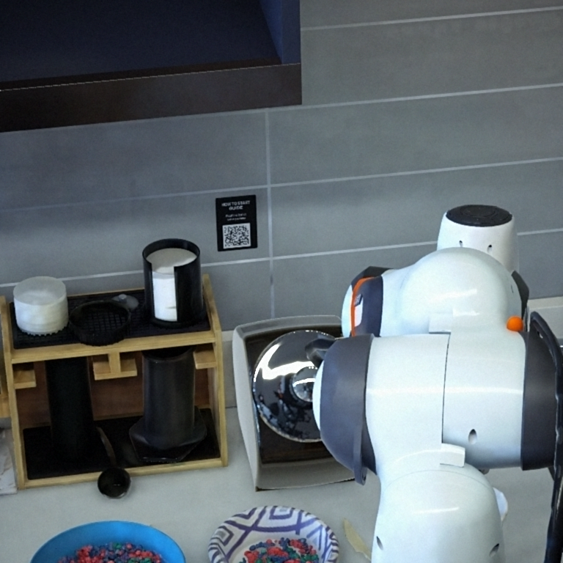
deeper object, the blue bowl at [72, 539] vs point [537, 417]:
blue bowl at [72, 539]
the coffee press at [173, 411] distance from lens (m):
2.7
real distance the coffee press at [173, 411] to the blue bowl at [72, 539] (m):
0.2
